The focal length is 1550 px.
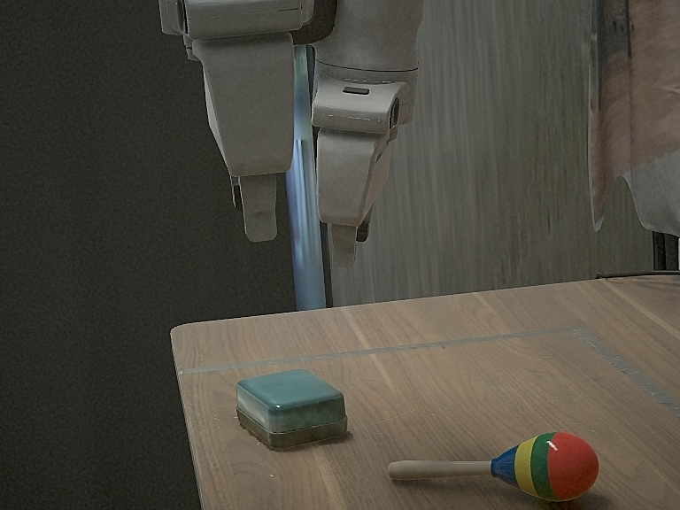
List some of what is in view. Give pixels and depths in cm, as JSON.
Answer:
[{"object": "teal box", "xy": [294, 410], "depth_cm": 147.5}]

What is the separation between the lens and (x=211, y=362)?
1.79 metres

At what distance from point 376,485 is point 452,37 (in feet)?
6.11

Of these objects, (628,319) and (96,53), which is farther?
(96,53)

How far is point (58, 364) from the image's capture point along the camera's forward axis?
307.0 cm

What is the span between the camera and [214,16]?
844mm

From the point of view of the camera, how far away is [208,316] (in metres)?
3.10

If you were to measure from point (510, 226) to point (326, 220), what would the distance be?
6.475ft

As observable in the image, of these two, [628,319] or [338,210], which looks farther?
[628,319]

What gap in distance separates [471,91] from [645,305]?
130.5 cm

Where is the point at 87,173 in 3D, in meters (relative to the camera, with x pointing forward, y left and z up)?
(3.004, 0.489, 0.158)

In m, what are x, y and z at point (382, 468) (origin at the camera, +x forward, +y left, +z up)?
(1.409, -0.038, -0.194)

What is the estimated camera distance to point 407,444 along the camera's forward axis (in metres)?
1.47

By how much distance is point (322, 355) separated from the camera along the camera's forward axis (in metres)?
1.78

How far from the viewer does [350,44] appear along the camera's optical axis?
4.209 feet

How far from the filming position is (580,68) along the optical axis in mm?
3156

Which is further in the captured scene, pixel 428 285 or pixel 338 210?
pixel 428 285

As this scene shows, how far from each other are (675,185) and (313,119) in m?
0.91
